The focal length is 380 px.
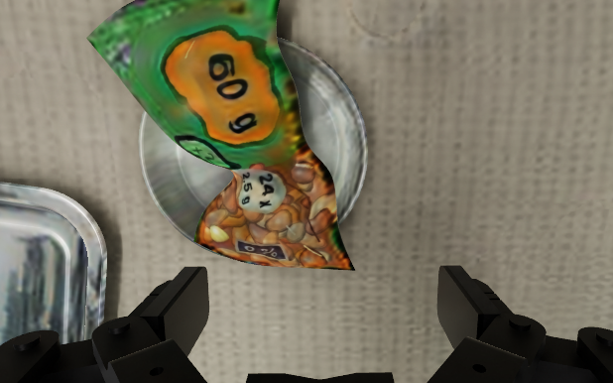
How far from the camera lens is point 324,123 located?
25.3 centimetres

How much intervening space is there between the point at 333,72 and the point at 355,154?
0.053 meters

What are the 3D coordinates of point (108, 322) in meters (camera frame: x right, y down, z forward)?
(-0.050, 0.033, 0.104)

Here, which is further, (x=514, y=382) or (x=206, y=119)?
(x=206, y=119)

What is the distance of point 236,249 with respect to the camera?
9.44 inches

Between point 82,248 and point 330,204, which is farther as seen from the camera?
point 82,248

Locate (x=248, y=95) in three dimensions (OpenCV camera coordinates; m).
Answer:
(-0.031, -0.051, 0.205)

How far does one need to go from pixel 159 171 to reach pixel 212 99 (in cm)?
7.7

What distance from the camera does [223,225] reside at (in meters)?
0.233

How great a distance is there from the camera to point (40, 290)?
288 millimetres

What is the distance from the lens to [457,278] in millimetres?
125

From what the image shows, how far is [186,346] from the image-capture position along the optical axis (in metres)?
0.126

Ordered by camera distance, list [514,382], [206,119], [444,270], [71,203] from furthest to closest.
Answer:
[71,203] → [206,119] → [444,270] → [514,382]

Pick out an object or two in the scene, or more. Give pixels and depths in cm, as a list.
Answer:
- green orange chip bag (229, 49): 20.2 cm

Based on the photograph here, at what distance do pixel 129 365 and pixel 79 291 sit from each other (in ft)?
0.809

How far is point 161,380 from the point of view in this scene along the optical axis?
0.074m

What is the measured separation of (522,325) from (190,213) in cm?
21.6

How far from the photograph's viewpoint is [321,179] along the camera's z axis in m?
0.228
